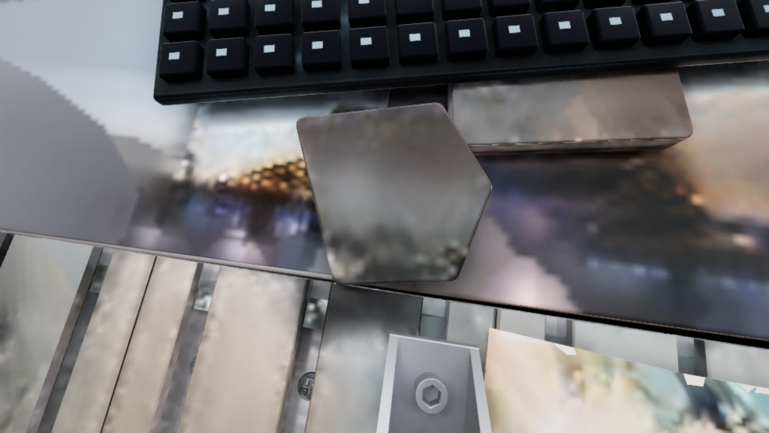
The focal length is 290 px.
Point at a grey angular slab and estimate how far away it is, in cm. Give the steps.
Pixel: (396, 180)
Edge pixels: (315, 206), (491, 186)
Span in pixels = sqrt((491 - 315)**2 + (206 - 186)**2) = 177 px
True span ~ 5.9 cm
Distance = focal length * true span / span in pixels = 290 * 5.9 / 177 = 9.7 cm
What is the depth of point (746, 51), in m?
0.110
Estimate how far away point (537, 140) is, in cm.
11.2
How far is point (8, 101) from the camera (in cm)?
13.9
